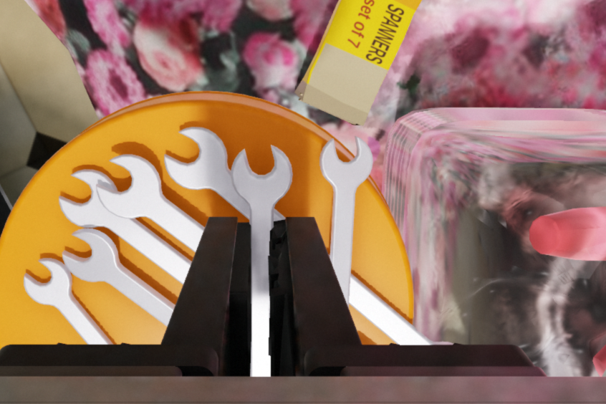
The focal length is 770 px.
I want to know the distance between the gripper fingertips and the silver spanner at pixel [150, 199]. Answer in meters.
Roughly 0.037 m.
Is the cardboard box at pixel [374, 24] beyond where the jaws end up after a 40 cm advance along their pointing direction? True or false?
False
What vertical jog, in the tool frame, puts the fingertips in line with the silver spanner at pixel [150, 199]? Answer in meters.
It's 0.014 m up.
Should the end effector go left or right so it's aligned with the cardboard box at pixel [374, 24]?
That's right.
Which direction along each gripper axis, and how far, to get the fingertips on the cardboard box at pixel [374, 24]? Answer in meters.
It's 0.056 m right, 0.053 m up and 0.227 m forward in the gripper's frame.
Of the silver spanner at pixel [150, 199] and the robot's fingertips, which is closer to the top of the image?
The silver spanner at pixel [150, 199] is closer to the top edge than the robot's fingertips.
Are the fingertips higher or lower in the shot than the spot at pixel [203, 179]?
In the shot, the fingertips appear lower than the spot at pixel [203, 179].
